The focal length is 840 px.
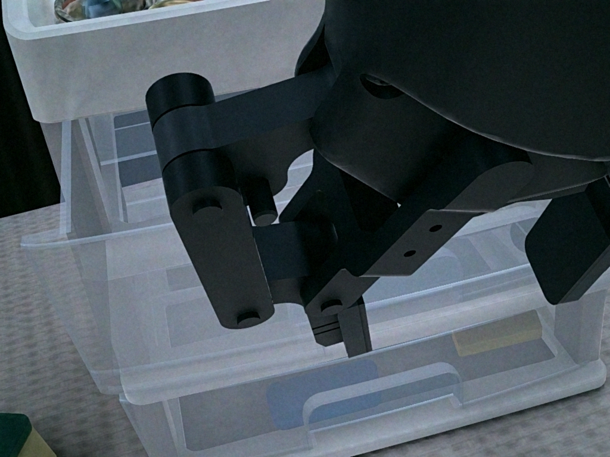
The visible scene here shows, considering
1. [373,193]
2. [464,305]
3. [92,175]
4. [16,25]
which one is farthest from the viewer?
[464,305]

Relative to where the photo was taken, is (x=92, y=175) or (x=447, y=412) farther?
(x=447, y=412)

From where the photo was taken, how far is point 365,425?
37.4cm

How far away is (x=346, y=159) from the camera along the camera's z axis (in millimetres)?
139

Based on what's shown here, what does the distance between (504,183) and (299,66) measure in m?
0.040

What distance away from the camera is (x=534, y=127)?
10.5 cm

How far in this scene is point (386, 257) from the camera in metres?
0.160

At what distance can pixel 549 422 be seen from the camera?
37.5 cm

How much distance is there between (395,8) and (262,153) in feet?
0.146

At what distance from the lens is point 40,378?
44.4 centimetres

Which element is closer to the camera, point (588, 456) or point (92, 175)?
point (92, 175)

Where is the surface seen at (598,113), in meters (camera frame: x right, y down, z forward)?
(0.035, -0.014, 0.100)

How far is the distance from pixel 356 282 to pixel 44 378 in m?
0.311

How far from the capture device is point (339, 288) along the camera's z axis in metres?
0.179

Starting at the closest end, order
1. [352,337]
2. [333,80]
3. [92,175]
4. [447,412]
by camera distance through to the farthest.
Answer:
1. [333,80]
2. [352,337]
3. [92,175]
4. [447,412]

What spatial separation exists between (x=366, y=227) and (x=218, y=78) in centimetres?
11.4

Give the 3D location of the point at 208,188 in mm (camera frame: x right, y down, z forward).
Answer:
(-15, -6, 133)

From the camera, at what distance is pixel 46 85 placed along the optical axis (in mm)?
256

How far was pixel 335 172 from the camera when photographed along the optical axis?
0.174 meters

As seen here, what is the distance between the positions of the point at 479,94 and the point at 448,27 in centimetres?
1.0

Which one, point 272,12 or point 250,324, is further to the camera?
point 272,12

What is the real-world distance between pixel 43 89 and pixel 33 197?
0.736 metres

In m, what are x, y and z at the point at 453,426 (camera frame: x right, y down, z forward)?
(0.066, 0.089, 0.374)
